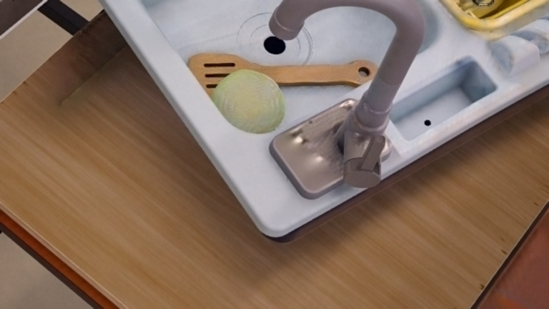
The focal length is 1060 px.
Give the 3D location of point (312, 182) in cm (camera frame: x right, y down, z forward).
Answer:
(2.7, 1.9, 75.1)

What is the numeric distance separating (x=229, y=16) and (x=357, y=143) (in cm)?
20.9

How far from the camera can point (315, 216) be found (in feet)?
2.483

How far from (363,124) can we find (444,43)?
14.7 centimetres

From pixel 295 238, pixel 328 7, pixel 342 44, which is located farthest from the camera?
pixel 342 44

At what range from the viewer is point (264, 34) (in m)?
0.889

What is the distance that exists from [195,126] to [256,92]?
69 millimetres

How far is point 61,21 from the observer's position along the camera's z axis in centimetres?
152.7

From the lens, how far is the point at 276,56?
2.888 feet

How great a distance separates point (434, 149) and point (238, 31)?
191 mm

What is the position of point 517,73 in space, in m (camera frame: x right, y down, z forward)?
(0.192, -0.064, 0.839)

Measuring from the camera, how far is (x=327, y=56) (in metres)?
0.887

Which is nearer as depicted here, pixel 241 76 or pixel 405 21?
pixel 405 21

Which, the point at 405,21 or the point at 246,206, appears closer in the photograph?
the point at 405,21

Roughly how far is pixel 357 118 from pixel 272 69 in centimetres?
14.8

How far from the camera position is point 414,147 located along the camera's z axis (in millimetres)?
790

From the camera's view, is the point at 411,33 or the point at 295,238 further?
the point at 295,238

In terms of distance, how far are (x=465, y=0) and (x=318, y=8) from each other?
1.138 feet

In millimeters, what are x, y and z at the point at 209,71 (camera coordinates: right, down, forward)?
(-52, -66, 851)

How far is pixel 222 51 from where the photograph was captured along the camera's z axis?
0.871 m

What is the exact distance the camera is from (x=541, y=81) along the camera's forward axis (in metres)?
0.842

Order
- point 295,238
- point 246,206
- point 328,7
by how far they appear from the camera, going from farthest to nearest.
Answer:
point 295,238 → point 246,206 → point 328,7

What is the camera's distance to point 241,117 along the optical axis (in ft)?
2.670
